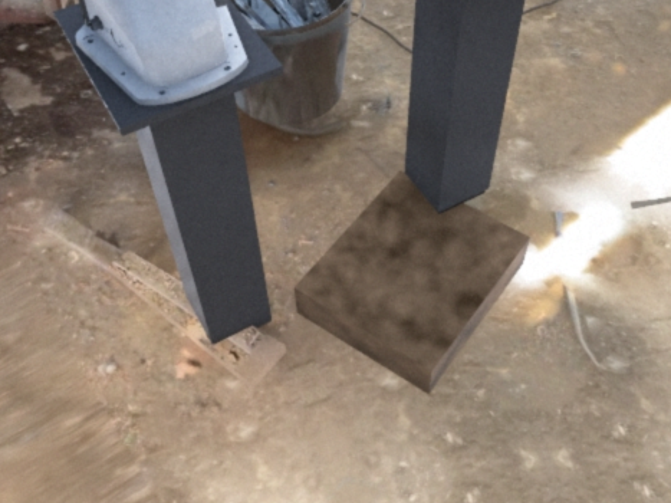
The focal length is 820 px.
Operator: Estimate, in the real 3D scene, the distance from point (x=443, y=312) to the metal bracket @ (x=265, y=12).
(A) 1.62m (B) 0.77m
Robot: B
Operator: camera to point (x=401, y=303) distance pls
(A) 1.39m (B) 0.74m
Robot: A
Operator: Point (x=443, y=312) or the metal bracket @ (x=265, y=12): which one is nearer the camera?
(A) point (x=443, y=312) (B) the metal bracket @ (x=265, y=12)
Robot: A
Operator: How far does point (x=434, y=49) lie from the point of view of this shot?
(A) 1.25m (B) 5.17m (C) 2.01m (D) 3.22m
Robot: A
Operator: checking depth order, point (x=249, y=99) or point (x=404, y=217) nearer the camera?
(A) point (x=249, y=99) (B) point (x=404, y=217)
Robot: B
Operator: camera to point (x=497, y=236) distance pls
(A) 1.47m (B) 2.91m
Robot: A
